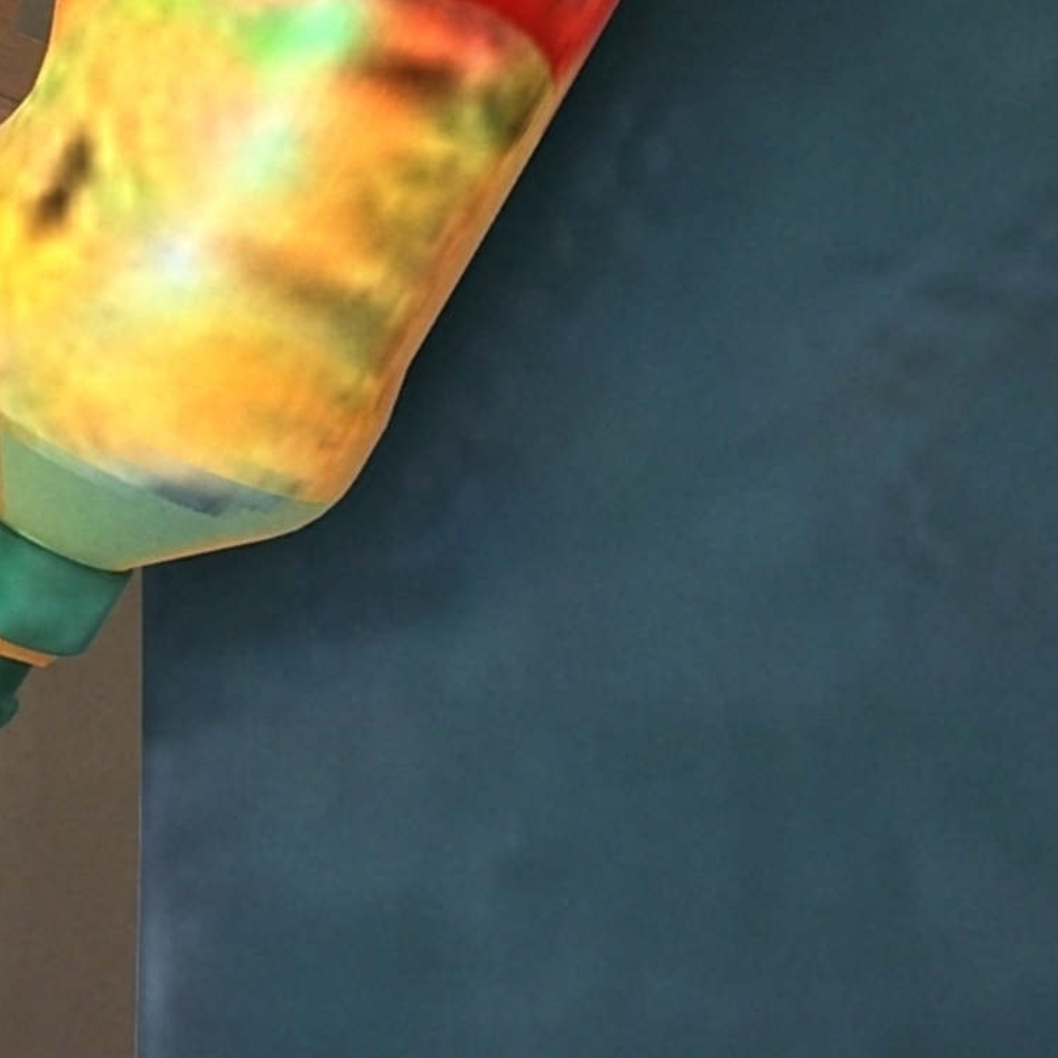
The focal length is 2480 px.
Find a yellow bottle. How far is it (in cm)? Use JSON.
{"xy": [288, 157], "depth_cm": 27.1}
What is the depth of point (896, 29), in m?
0.294
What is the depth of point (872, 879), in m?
0.288
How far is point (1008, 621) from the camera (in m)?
0.283
